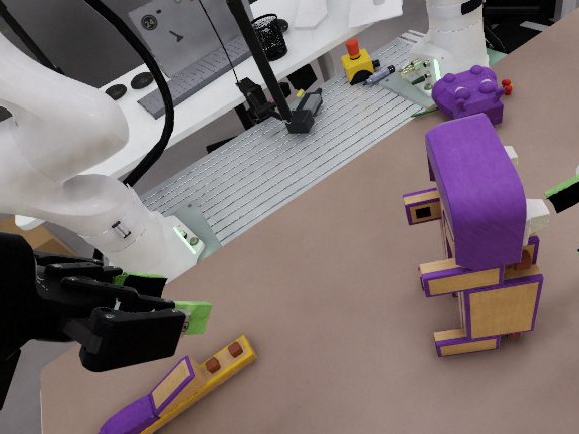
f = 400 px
Estimate the depth separation of the surface at (547,149) relative to the purple toy block at (462,170). [m] No need to be exact. about 0.29 m
Give me the depth of the mesh cup at (282,50). [m] No need to be exact. about 1.13 m
Give me the range from the camera to the surface at (324,112). [m] No need to be exact. about 1.08 m
Compare the surface at (299,84) with the surface at (26,430): which one is closer to the camera? the surface at (299,84)
Any idea how far the purple toy block at (462,170) is from the surface at (299,84)? [m] No need to be exact. about 0.97 m
Guess how far the surface at (245,420) is from the lens. [m] No need to be exact. about 0.46 m
Please tell me whether the surface at (256,397) or the surface at (495,99) is farther from the camera. the surface at (495,99)
I want to know how far the mesh cup at (282,50) is from the surface at (324,112). [m] No need to be exact. about 0.22 m
